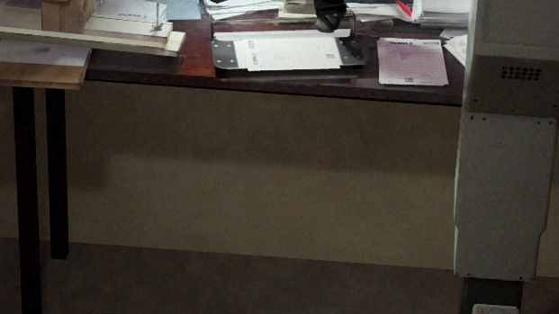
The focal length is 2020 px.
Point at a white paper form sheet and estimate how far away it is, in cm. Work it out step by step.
Position in the image: (414, 67)
Edge pixels: (382, 60), (444, 62)
Size in pixels = √((444 - 382)² + (62 - 60)²) = 62 px
True size ≈ 13.7 cm
Distance from the camera = focal length × true size / size in pixels = 2020 × 13.7 / 62 = 446.4 cm
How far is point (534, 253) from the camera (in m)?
4.04
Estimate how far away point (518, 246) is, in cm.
402.9
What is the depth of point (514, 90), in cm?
375.9
